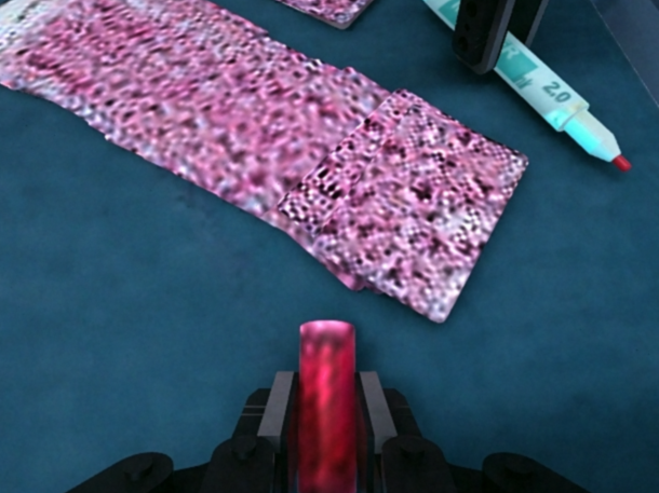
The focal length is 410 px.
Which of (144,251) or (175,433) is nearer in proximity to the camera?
(175,433)

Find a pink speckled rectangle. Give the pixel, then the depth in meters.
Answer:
(312, 191), 0.172 meters

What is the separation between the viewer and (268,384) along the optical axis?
5.70 inches

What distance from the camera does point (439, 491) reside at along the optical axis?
7.1 centimetres

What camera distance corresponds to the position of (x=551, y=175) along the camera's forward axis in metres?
0.183

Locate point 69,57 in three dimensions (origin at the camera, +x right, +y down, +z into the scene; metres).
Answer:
(-0.130, -0.095, 0.205)

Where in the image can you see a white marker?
(536, 78)

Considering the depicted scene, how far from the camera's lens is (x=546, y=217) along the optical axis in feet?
0.572

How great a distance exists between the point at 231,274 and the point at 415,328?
0.073 meters

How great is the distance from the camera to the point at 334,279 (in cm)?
16.1

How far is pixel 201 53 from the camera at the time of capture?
0.208 metres

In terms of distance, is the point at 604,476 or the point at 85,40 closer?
the point at 604,476

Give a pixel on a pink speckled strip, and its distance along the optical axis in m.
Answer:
(149, 99), 0.194 m

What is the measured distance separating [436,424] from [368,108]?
137mm

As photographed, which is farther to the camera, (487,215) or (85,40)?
(85,40)

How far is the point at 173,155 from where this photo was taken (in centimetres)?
18.2

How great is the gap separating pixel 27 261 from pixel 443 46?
0.709 ft

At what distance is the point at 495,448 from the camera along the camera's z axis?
13.8 centimetres

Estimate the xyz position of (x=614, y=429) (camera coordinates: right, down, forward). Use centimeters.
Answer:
(9.6, 6.2, 14.1)

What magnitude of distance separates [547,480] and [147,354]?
5.04 inches
